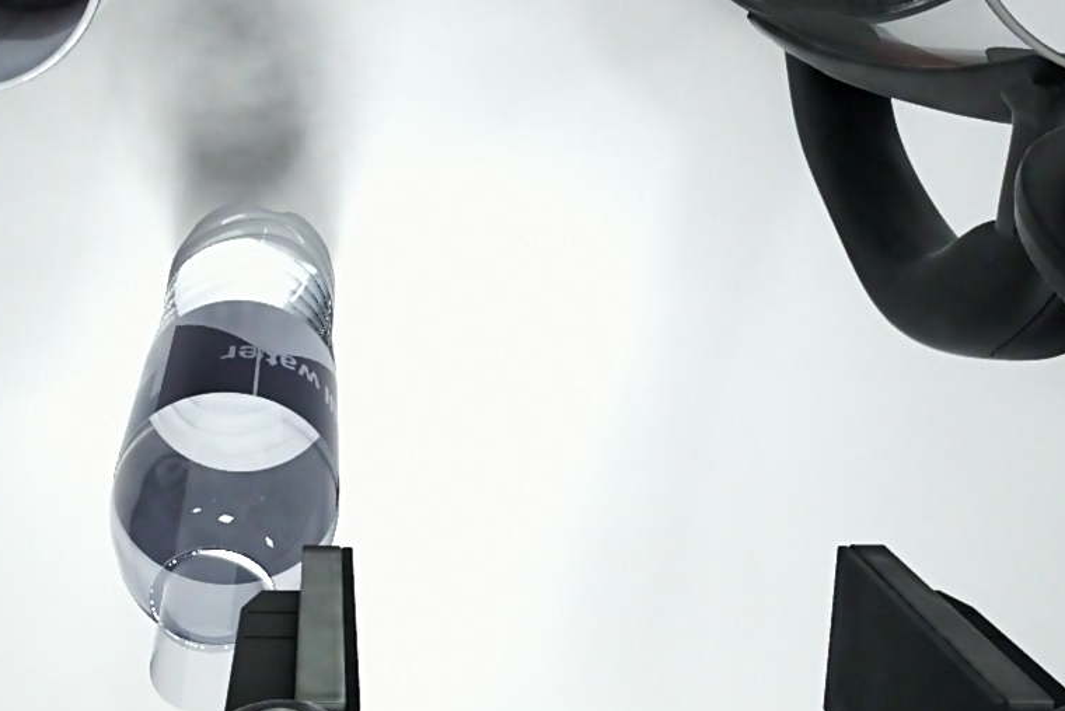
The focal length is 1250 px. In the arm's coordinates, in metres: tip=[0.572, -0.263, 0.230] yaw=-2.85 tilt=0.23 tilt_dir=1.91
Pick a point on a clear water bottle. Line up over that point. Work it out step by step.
Clear water bottle: at (262, 431)
Where the gripper would land: (414, 28)
Gap right in the picture: about -0.048 m
Gap up in the picture: about -0.069 m
Picture right, in the arm's axes = (cos(yaw), sin(yaw)) = (cos(-2.85), sin(-2.85)) = (-0.958, -0.287)
Picture up, in the arm's axes = (-sin(yaw), cos(yaw)) = (0.287, -0.958)
Move = gap right * picture right + gap up * picture up = -0.048 * (-0.958, -0.287) + (-0.069) * (0.287, -0.958) = (0.026, 0.080) m
Target = tip + move = (0.572, -0.263) + (0.026, 0.080) = (0.598, -0.183) m
Length of the move = sqrt(0.026^2 + 0.080^2) = 0.084 m
Already lined up (within 0.02 m)? 0.084 >= 0.02, so no
